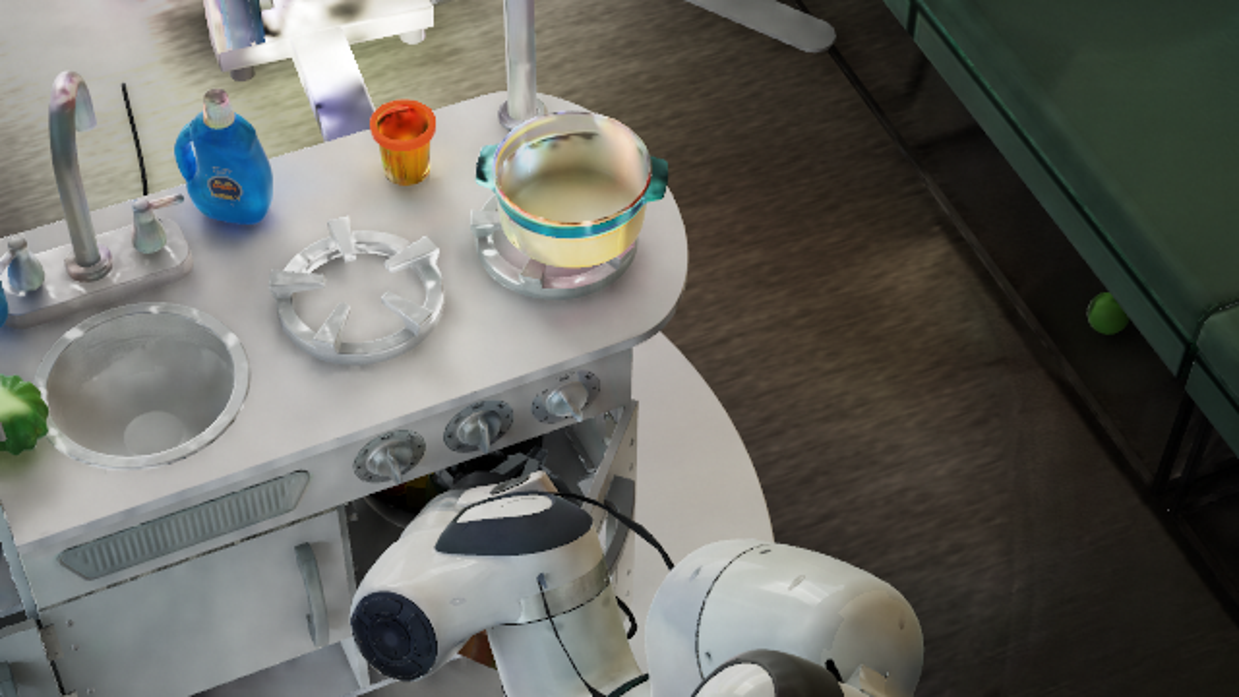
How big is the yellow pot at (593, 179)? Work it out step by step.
Actual size: about 13.2 cm
Opposite edges: (501, 227), (646, 146)
Apparent size = sqrt((646 - 501)^2 + (227 - 146)^2) = 166 px
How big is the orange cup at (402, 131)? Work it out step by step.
Actual size: about 7.1 cm
Opposite edges: (402, 99), (402, 185)
Apparent size = 185 - 99 = 86 px
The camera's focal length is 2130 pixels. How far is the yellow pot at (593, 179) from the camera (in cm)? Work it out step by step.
Depth = focal length * actual size / apparent size = 2130 * 13.2 / 166 = 169.4 cm
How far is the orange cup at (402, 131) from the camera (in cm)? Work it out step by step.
Depth = focal length * actual size / apparent size = 2130 * 7.1 / 86 = 175.8 cm
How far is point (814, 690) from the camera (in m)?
1.116
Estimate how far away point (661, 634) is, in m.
1.307
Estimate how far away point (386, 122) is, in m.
1.766
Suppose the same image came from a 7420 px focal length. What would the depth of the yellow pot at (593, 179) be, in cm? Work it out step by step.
Depth = focal length * actual size / apparent size = 7420 * 13.2 / 166 = 590.0 cm
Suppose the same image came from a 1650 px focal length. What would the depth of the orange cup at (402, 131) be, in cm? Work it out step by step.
Depth = focal length * actual size / apparent size = 1650 * 7.1 / 86 = 136.2 cm
